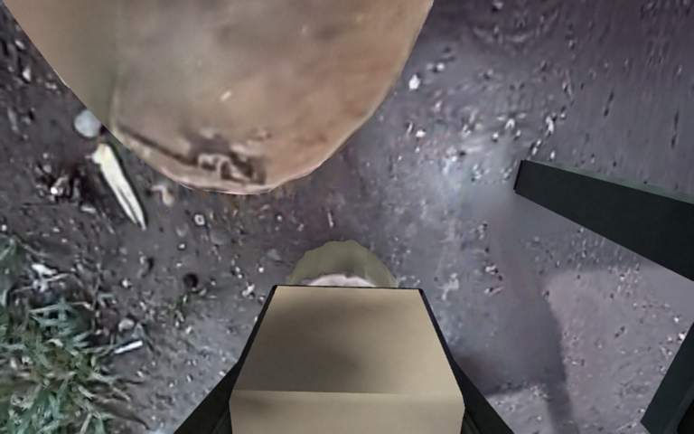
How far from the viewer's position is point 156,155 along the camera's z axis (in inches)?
5.67

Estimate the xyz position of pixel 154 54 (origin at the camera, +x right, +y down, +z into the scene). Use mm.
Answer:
(-82, -69, 131)

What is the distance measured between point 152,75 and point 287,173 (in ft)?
0.23

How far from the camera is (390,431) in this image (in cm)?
6.9

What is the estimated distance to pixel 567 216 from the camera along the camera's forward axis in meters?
0.29

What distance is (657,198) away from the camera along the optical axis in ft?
0.68

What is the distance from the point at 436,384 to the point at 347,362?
21 millimetres

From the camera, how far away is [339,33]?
0.12 metres

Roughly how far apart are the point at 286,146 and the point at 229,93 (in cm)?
3.2

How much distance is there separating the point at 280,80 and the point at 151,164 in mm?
73

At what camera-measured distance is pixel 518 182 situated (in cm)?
38.7

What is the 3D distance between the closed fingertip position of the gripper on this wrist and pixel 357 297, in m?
0.02

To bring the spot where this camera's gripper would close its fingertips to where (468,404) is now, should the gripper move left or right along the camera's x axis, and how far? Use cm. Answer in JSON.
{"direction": "right", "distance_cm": 2.8}

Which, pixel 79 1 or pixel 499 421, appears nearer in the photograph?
pixel 499 421

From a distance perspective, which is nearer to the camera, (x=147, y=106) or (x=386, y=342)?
(x=386, y=342)

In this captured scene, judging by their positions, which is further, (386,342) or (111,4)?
(111,4)

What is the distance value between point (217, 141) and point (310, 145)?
4.3 cm

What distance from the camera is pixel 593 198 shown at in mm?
264

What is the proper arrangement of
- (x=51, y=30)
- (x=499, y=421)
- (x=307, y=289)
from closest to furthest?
(x=499, y=421)
(x=307, y=289)
(x=51, y=30)

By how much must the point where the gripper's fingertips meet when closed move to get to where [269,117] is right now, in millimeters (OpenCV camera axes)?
(-34, -90, 38)

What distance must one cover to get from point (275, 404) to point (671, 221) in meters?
0.26

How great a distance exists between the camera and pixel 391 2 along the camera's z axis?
12.1cm

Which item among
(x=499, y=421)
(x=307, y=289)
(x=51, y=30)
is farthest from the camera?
(x=51, y=30)

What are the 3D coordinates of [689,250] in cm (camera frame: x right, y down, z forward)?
(20.5, 2.0, 18.6)

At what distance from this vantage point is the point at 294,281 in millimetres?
369

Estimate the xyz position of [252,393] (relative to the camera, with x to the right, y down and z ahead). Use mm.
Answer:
(-20, 38, 67)

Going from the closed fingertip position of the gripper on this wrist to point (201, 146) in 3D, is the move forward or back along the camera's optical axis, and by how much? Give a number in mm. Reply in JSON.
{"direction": "forward", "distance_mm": 43}
